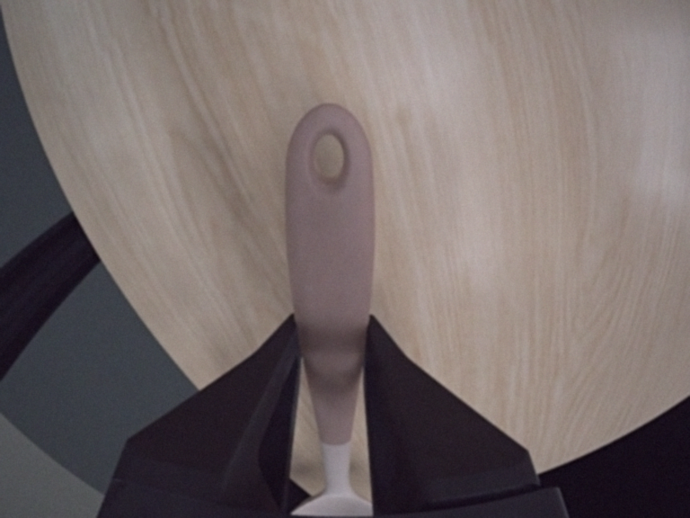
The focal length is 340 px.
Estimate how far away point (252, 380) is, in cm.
6.5
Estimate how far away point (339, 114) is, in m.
0.071
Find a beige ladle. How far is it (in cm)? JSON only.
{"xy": [333, 246], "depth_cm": 8.4}
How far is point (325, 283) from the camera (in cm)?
8.9
